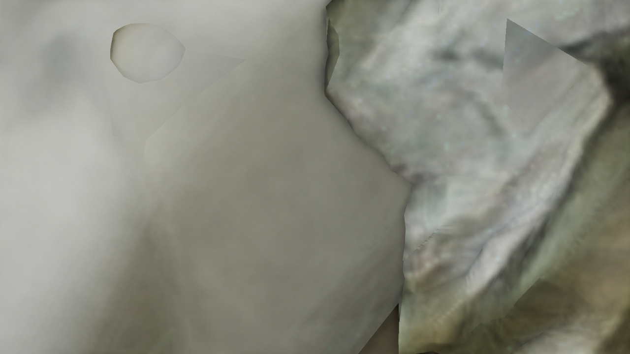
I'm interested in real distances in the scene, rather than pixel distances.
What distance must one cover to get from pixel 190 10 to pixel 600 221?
0.11 m

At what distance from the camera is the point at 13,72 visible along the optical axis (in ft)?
0.83

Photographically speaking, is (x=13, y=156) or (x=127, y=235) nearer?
(x=13, y=156)

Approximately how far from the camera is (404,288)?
0.33 m

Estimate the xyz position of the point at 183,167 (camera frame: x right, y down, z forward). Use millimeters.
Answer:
(-31, -2, 284)

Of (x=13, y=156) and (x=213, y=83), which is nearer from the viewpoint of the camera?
(x=13, y=156)

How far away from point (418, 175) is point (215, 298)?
0.06 metres

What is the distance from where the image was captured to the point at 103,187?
27.5 centimetres

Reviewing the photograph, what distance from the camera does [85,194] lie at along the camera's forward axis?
272mm

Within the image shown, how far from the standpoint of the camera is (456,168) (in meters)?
0.30

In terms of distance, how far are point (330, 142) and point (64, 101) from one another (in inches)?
2.62

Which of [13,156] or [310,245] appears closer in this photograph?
[13,156]

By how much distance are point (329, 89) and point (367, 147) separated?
21mm

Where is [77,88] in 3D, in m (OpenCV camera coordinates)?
(-0.053, -0.020, 0.268)

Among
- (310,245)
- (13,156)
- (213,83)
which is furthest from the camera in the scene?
(310,245)

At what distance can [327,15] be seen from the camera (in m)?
0.28

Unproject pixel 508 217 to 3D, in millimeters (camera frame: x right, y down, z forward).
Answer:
(50, 11, 312)

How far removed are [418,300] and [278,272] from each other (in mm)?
45

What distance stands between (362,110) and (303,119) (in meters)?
0.01

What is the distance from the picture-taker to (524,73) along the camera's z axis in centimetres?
27.9

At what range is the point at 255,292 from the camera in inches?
11.97

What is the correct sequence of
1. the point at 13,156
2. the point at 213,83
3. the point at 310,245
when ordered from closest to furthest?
the point at 13,156 → the point at 213,83 → the point at 310,245

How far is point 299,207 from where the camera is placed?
0.30 metres
